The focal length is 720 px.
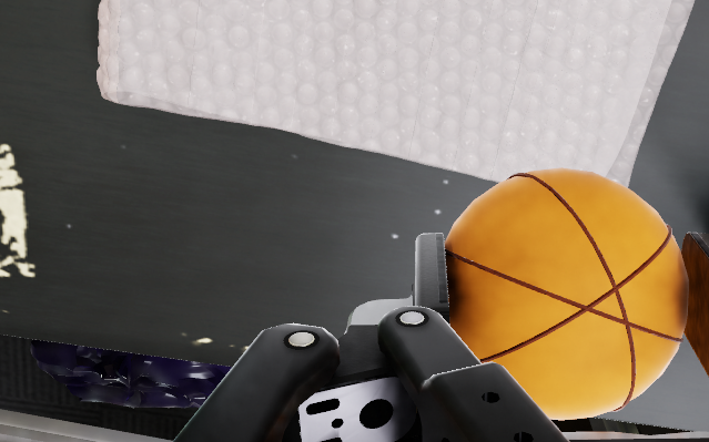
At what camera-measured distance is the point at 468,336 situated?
0.152 m

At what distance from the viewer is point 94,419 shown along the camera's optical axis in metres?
1.390

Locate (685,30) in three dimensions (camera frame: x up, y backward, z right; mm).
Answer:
(91, -329, 158)

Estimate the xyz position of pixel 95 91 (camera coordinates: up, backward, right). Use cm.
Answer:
(6.3, -36.5, -12.5)

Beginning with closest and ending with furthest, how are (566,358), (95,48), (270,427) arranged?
(270,427) → (566,358) → (95,48)

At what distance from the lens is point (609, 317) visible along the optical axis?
13.8 centimetres

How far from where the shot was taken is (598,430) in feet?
3.238

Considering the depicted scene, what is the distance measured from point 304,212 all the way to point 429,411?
28.4cm

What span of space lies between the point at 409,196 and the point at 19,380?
1.213 m

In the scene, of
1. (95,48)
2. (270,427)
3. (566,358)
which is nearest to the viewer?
(270,427)

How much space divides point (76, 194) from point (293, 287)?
0.398 ft

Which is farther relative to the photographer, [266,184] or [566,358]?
[266,184]

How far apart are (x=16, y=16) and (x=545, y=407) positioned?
0.314 meters

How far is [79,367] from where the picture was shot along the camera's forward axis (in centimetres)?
125.0

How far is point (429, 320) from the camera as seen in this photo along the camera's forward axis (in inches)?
4.81

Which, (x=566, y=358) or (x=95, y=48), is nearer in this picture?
(x=566, y=358)

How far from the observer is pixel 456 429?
0.092 m

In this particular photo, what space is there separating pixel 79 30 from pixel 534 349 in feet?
0.959

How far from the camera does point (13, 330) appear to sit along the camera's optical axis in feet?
1.388

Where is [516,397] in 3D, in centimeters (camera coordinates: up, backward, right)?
(-2.4, -9.5, 2.2)

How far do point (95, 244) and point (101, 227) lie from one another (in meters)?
0.011

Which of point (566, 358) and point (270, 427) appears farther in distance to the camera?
point (566, 358)

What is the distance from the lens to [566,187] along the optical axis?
0.151 meters
